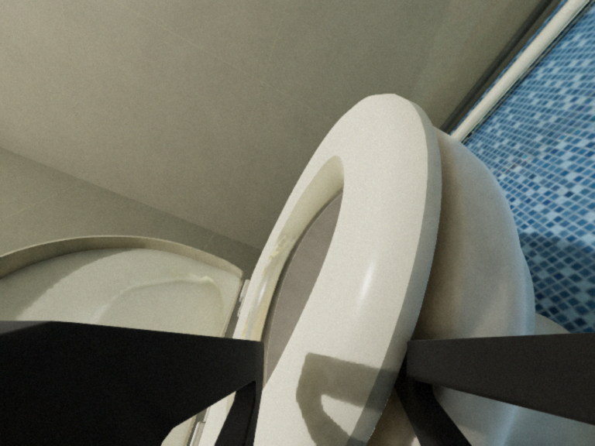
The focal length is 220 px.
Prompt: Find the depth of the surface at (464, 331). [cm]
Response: 7.7 centimeters.

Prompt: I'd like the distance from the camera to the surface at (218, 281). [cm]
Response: 47.7 centimeters.

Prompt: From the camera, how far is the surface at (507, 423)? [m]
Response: 0.080 meters.

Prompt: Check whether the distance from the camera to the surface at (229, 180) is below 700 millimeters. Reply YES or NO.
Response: NO.

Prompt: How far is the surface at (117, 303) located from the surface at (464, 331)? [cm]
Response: 51.2 centimeters.

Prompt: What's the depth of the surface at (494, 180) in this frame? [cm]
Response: 11.4 centimeters.

